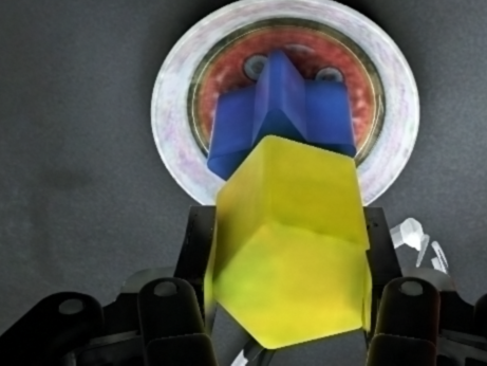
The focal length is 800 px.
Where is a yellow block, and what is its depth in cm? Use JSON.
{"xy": [312, 267], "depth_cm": 18.8}
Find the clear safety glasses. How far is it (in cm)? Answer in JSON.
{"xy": [404, 235], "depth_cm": 29.1}
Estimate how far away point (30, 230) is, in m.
0.298
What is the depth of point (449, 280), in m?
0.178
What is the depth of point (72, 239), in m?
0.301
